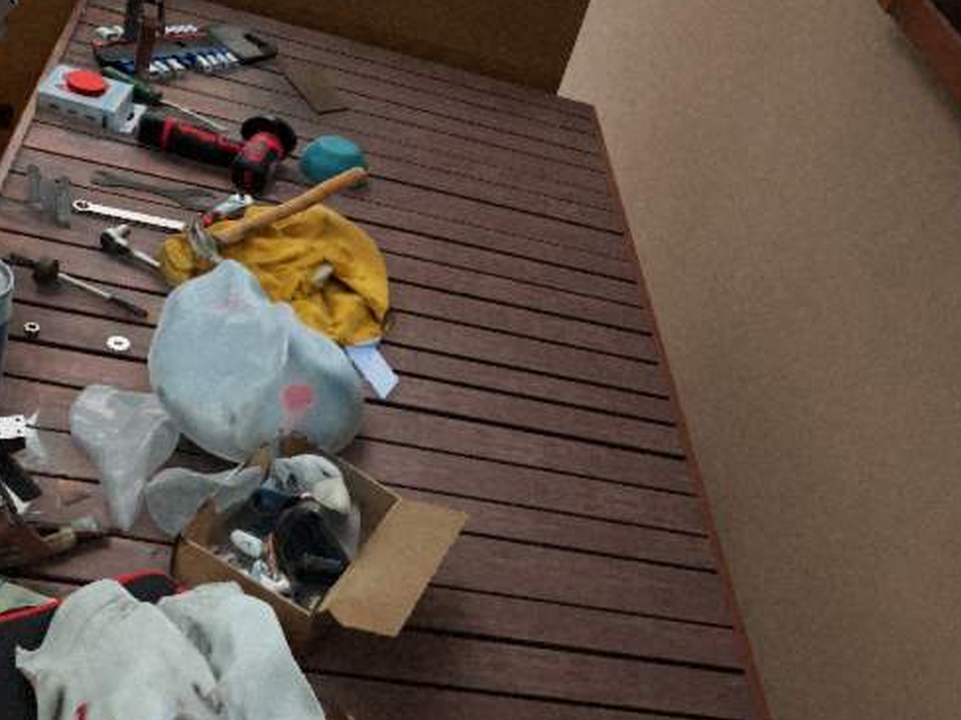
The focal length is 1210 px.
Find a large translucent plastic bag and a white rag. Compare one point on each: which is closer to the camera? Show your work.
Large translucent plastic bag: at (223, 357), depth: about 125.3 cm
White rag: at (201, 701), depth: about 92.7 cm
Compare the depths: 92.7 < 125.3
Closer: white rag
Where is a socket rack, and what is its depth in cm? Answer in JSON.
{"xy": [201, 42], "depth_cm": 202.7}
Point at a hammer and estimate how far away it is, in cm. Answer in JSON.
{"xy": [306, 201], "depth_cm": 159.5}
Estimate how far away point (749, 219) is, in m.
2.46
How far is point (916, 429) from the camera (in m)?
1.76
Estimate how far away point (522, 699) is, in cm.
123.1
